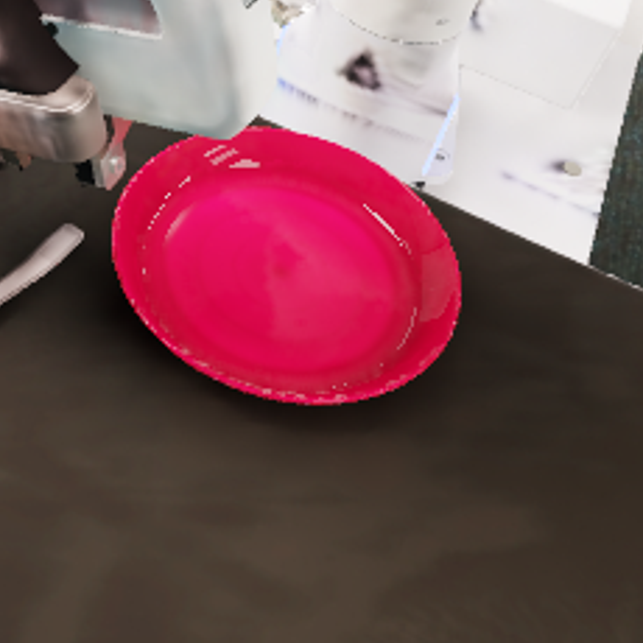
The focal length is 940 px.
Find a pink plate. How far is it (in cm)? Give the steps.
Location: (194, 230)
Opposite edges: (117, 209), (455, 322)
Size in the image = √((455 − 117)² + (322 − 209)²) = 356 px
Real size ≈ 18.5 cm
Depth = focal length × real size ÷ size in the image = 940 × 18.5 ÷ 356 = 48.8 cm
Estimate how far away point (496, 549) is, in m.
0.425
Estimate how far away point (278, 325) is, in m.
0.484
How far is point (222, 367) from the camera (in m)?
0.461
